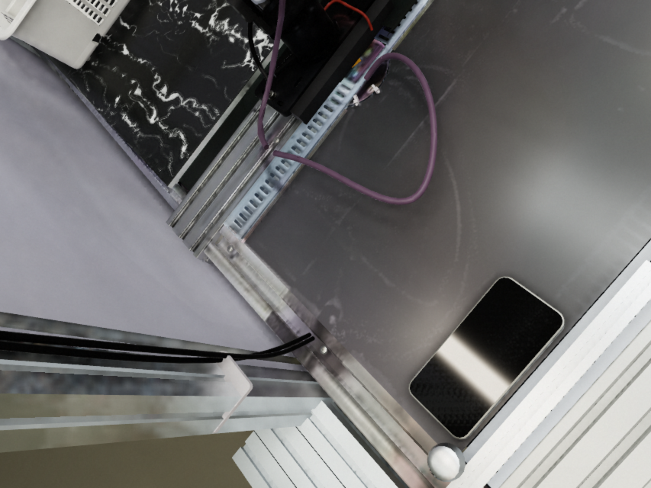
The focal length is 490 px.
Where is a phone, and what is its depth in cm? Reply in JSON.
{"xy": [494, 350], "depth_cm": 44.3}
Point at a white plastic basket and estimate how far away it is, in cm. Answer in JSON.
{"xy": [68, 44], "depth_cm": 85.9}
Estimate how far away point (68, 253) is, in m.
0.425
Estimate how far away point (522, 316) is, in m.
0.441
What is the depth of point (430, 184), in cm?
52.8
